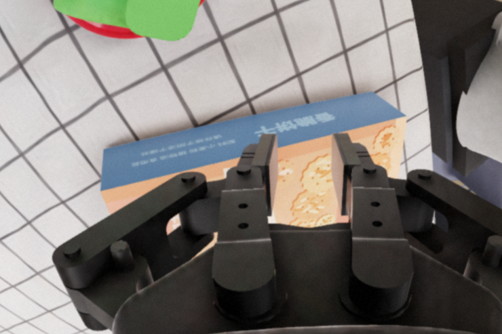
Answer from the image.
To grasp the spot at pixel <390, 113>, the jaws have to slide right.
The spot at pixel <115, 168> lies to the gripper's left.
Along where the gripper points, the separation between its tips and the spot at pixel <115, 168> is 2 cm.
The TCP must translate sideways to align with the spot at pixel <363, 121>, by 4 cm right.
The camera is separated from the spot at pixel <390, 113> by 24 cm.
